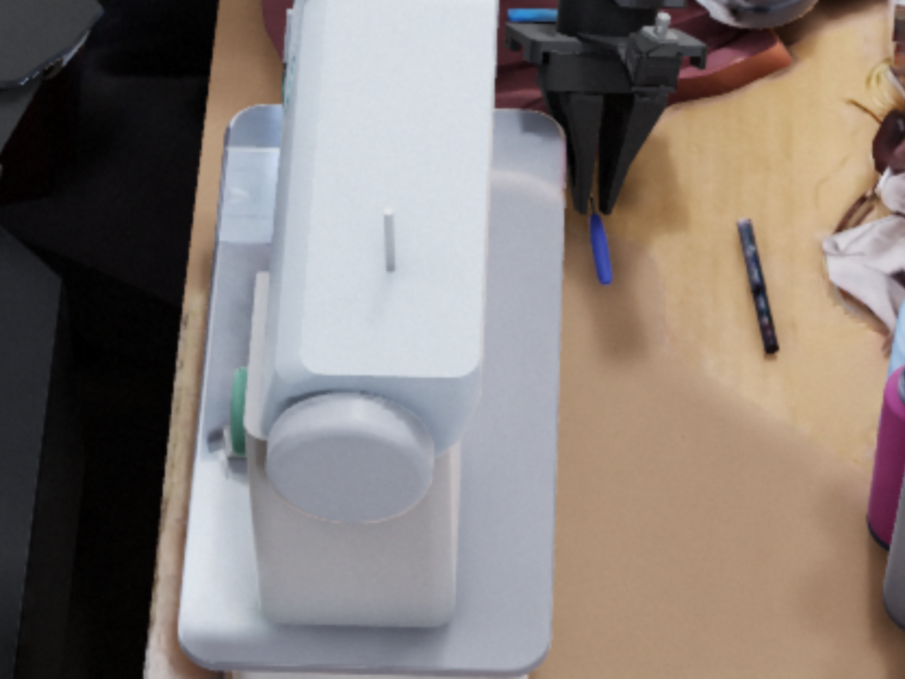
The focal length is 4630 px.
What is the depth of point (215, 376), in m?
2.46
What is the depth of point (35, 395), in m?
3.15
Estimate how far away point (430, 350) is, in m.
2.20
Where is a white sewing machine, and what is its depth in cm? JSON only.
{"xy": [333, 465], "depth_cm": 220.7}
